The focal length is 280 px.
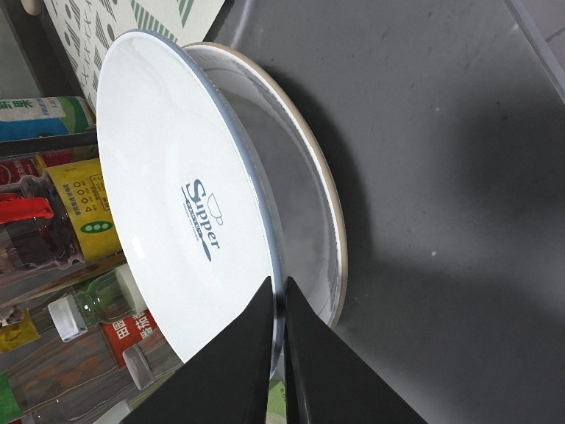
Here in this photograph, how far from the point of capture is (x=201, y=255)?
19.9 cm

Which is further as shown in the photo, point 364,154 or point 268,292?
point 364,154

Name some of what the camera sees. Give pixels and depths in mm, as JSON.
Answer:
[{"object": "black shelf rack", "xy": [50, 142], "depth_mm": 258}, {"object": "large white deep plate", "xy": [193, 195], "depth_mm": 184}]

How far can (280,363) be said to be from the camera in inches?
10.01

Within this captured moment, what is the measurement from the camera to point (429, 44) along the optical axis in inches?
3.89

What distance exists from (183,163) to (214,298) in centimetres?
9.7

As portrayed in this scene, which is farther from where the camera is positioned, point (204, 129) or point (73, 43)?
point (73, 43)

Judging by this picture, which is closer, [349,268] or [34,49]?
[349,268]

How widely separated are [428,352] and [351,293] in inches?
1.84

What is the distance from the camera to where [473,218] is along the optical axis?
0.11 m

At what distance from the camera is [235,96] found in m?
0.16

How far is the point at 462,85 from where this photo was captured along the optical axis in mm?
96

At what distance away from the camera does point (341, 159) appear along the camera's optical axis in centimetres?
14.0

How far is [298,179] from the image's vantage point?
15.5cm

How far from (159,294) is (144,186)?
8.6 cm

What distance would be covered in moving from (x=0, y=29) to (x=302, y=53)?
619mm

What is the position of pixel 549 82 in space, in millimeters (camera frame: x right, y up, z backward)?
(78, 38, -81)

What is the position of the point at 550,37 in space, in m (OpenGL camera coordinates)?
(0.586, 0.382, -0.606)
